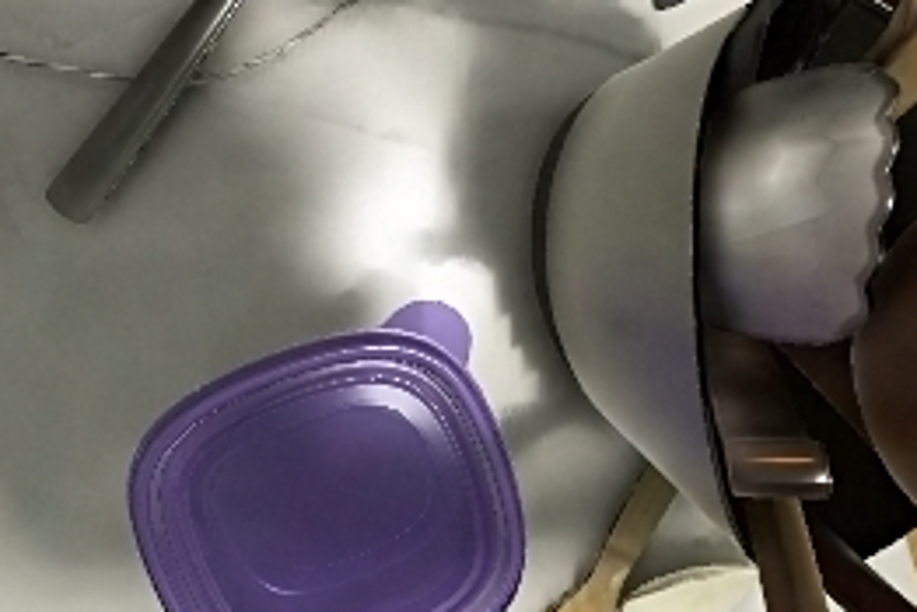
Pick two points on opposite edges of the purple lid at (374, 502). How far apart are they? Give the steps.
True span ≈ 16.8 cm
Endpoints: (151, 584), (510, 454)
Span in the image = √((510 − 151)² + (584 − 454)²) = 382 px
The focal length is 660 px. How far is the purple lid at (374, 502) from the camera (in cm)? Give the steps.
Distance = focal length × true span / span in the image = 660 × 16.8 / 382 = 29.0 cm
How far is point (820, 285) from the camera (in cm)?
14.5
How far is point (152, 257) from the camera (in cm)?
32.6
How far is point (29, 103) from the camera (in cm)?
30.7
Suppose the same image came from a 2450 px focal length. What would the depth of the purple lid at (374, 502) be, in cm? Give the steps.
Distance = focal length × true span / span in the image = 2450 × 16.8 / 382 = 107.7 cm
